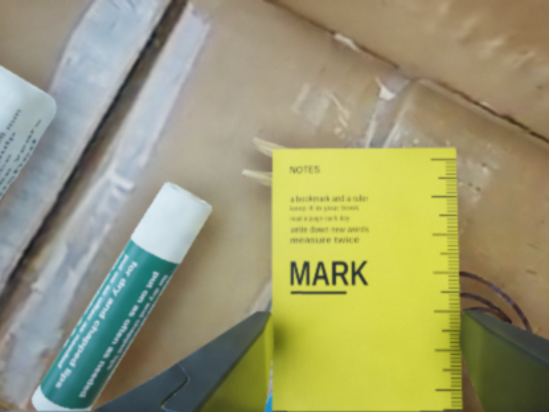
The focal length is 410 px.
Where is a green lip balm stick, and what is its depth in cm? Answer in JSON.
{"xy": [102, 318], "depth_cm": 11.5}
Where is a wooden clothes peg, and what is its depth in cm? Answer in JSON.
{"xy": [267, 176], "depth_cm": 12.5}
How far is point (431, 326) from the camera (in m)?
0.11
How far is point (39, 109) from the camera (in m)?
0.12
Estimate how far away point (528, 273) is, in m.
0.14
